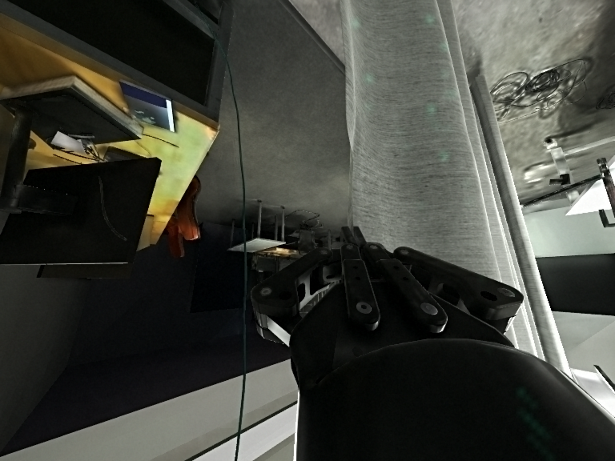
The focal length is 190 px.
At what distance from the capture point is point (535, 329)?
88.4 cm

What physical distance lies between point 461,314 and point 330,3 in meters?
1.53

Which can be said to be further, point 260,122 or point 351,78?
point 260,122

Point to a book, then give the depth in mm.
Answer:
[151, 112], 713 mm

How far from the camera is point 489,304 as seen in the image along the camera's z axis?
80mm

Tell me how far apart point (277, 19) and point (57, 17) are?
92.2 cm

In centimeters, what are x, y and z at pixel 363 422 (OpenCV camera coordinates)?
(1.0, 3.5, 3.4)

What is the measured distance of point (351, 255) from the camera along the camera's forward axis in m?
0.12

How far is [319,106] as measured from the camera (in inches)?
62.06

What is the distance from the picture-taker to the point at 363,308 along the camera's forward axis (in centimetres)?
7.3

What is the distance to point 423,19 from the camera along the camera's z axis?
1.023 feet

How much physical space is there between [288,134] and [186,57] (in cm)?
108.2

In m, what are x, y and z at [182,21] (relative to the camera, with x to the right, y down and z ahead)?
(-0.596, -1.002, 0.899)

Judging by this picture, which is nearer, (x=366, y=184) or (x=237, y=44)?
(x=366, y=184)

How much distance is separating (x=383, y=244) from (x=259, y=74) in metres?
1.65

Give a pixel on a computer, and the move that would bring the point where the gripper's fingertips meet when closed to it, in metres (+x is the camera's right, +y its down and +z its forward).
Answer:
(67,83), offset (-0.785, -0.463, 0.412)

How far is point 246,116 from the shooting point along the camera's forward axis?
167.7cm

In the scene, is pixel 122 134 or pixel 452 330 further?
pixel 122 134

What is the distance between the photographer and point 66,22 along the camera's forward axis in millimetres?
622

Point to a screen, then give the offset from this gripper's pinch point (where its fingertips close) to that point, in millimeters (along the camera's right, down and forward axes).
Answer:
(56, 200), offset (-843, -102, 429)
